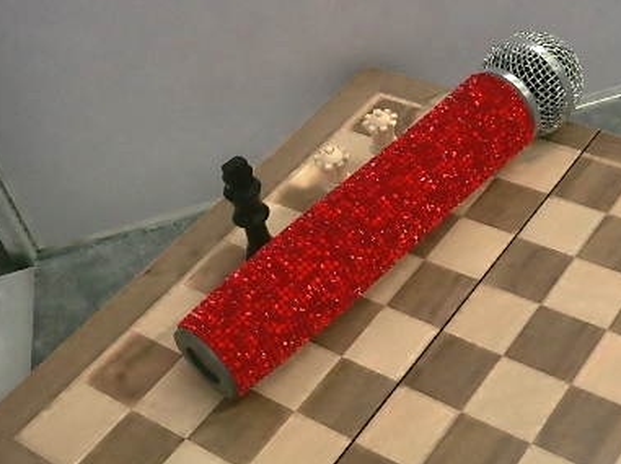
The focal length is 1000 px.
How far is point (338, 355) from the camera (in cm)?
40.3
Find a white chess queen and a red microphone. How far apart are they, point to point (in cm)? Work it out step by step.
White chess queen: pixel (380, 122), depth ≈ 44.3 cm
Red microphone: pixel (313, 295), depth ≈ 38.9 cm
Offset across the image ≈ 7.8 cm
Depth offset = 44.3 − 38.9 = 5.4 cm
Straight-line distance = √(offset across the image² + depth offset²) = √(7.8² + 5.4²) = 9.5 cm
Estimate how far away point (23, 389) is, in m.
0.410
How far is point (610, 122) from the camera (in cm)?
53.1
